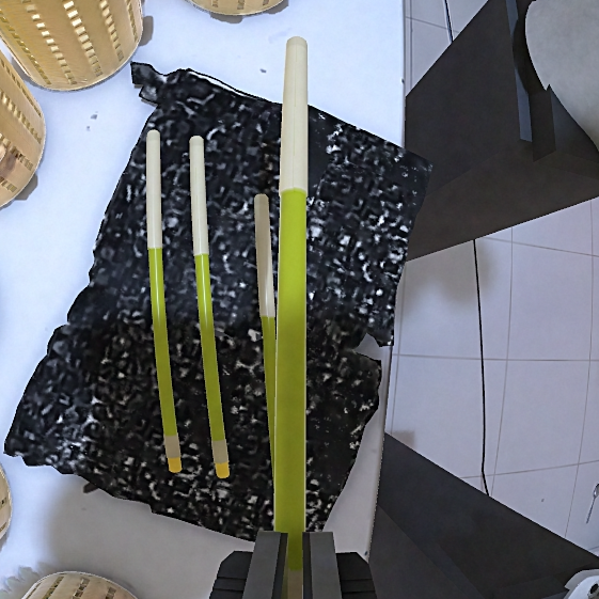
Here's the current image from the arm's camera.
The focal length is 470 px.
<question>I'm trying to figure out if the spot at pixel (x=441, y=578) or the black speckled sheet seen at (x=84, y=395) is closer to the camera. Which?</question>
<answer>The black speckled sheet seen at (x=84, y=395).</answer>
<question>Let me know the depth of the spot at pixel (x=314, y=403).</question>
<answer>24.1 cm.</answer>
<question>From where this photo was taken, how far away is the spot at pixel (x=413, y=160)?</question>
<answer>25.7 cm.</answer>
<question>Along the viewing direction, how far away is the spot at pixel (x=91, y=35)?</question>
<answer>18.7 cm.</answer>
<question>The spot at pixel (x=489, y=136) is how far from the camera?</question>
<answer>31.8 cm.</answer>
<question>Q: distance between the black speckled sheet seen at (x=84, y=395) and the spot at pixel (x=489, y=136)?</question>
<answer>31.9 cm.</answer>
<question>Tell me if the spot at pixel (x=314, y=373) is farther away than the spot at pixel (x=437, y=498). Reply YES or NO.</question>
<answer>NO.</answer>
